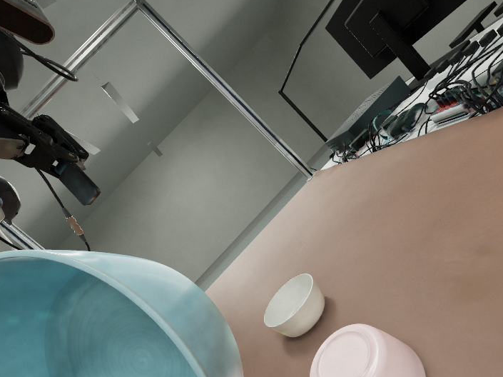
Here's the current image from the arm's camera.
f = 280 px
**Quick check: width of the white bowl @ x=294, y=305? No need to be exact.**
Close to 11 centimetres.

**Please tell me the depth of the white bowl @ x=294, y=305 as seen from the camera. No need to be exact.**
55 centimetres, roughly.

